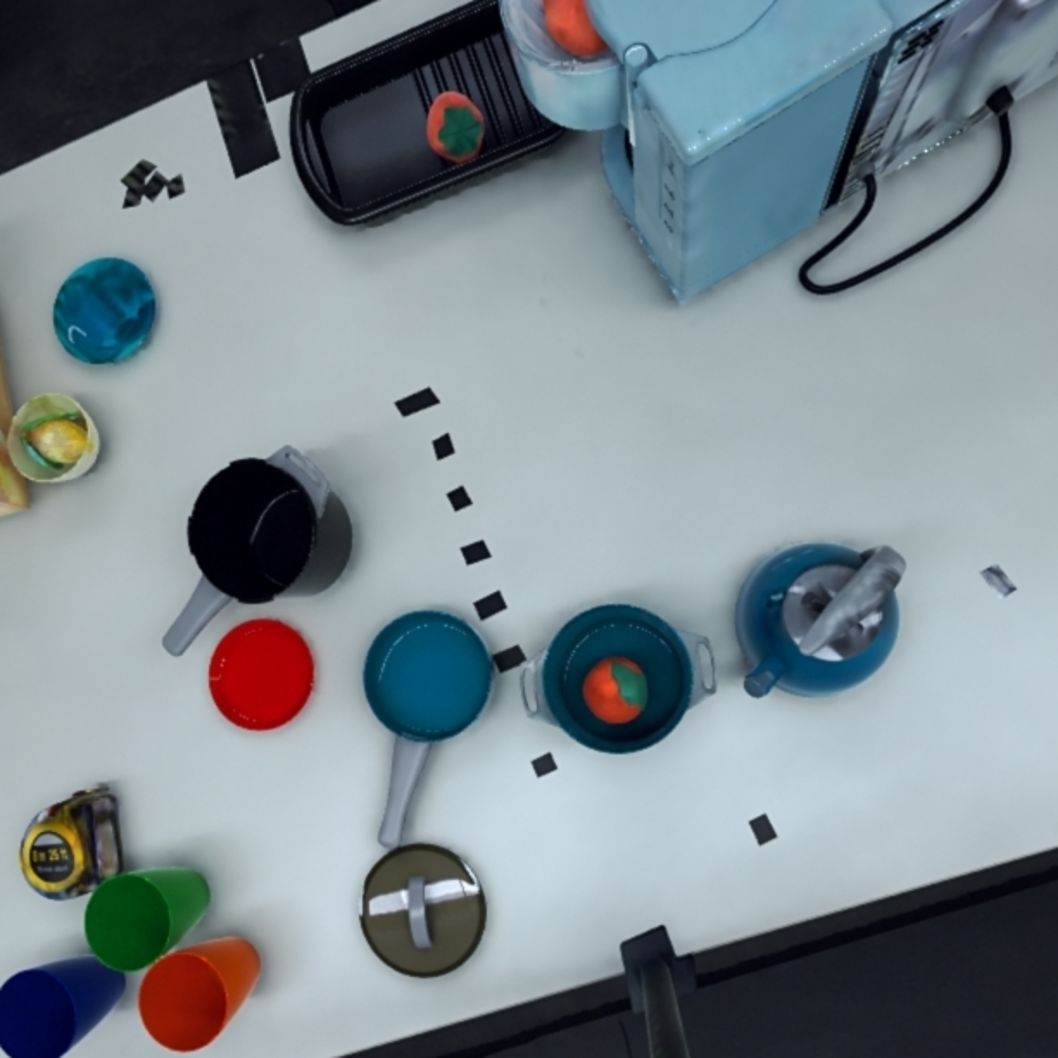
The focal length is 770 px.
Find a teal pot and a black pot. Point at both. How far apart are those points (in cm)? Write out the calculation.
Teal pot: at (604, 627), depth: about 65.9 cm
Black pot: at (275, 539), depth: about 70.2 cm
Difference across the image: about 30.7 cm
Depth difference = 70.2 - 65.9 = 4.3 cm
Total distance = sqrt(difference across the image^2 + depth difference^2) = sqrt(30.7^2 + 4.3^2) = 31.0 cm
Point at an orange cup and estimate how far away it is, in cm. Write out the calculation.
Pixel: (175, 1000)
Opposite edges: (166, 956), (231, 1020)
Apparent span = sqrt((231 - 166)^2 + (1020 - 956)^2) = 91 px
Actual span: about 7.7 cm
Depth = focal length * actual span / apparent span = 770 * 7.7 / 91 = 65.2 cm
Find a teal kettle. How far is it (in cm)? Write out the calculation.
Pixel: (770, 582)
Opposite edges: (735, 620), (900, 620)
Apparent span = 900 - 735 = 165 px
Actual span: about 12.1 cm
Depth = focal length * actual span / apparent span = 770 * 12.1 / 165 = 56.5 cm
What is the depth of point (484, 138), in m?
0.700
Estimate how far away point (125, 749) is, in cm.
71.8
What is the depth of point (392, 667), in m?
0.683
